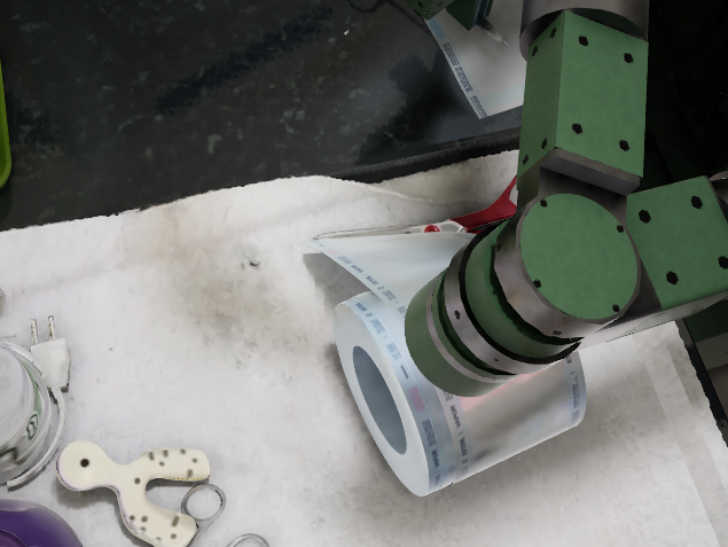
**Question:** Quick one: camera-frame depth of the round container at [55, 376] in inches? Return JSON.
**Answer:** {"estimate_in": 35.5}

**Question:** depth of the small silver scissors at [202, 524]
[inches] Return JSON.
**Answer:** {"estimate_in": 34.8}

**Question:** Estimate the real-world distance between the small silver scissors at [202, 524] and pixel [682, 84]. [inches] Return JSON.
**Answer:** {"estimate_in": 39.6}

